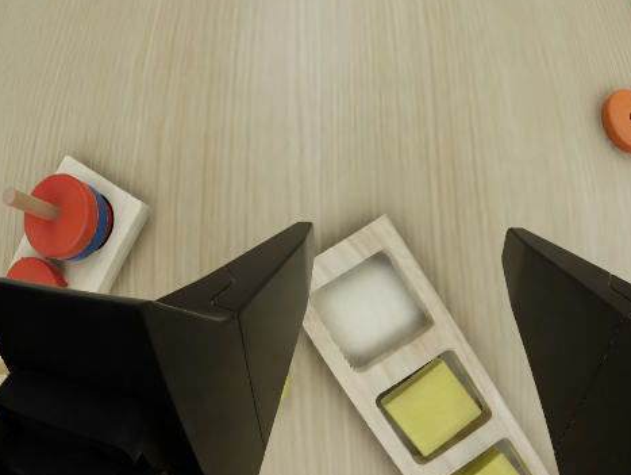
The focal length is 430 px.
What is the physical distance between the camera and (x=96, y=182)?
18.3cm

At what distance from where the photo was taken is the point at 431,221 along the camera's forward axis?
0.627 ft

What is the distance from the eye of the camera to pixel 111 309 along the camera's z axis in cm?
3.9

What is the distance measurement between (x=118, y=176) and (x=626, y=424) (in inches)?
8.48

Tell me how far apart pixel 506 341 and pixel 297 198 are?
0.12 metres

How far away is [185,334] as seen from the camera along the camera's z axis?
4.8cm

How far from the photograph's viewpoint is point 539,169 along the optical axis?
0.635ft

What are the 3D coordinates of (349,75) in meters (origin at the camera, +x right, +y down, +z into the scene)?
(0.016, -0.080, 0.202)

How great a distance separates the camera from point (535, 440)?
176 millimetres

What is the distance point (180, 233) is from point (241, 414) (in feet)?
0.46

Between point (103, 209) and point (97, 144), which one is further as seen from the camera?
point (97, 144)

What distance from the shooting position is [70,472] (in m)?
0.04

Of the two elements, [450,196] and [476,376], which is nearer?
[476,376]

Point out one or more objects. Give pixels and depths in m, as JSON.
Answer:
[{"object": "red ring", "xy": [68, 190], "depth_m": 0.162}, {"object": "orange ring", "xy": [623, 111], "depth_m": 0.186}, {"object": "blue ring", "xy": [103, 217], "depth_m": 0.175}]

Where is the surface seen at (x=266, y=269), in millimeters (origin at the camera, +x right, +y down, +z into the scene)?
(-9, 6, 78)

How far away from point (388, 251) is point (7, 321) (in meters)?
0.15

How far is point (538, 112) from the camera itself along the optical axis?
19.7 centimetres

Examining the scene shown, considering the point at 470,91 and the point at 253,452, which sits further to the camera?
the point at 470,91
